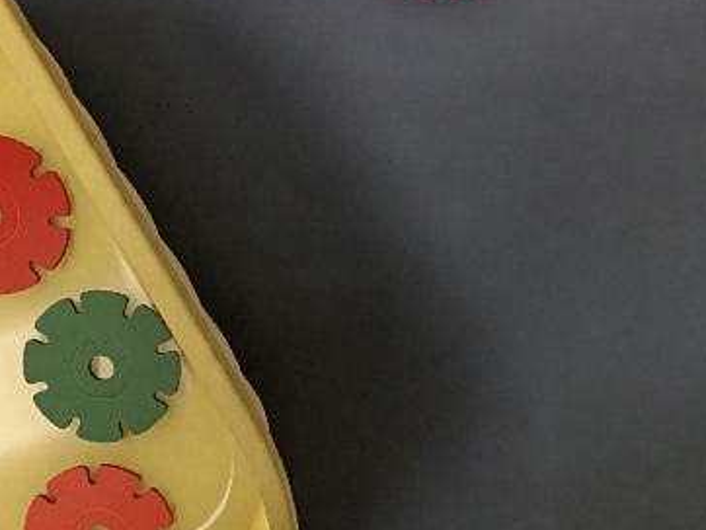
Along the camera's viewing axis, the dark green snowflake block at (45, 363) is 167 millimeters out.
The distance from the dark green snowflake block at (45, 363) to pixel (231, 24) is 81 millimeters.
The range from the camera to pixel (435, 497) is 174 millimeters.
A straight line from pixel (53, 86) to pixel (574, 139) would be 107 millimeters long.
Along the camera's viewing axis, pixel (699, 460) is 173 millimeters out.
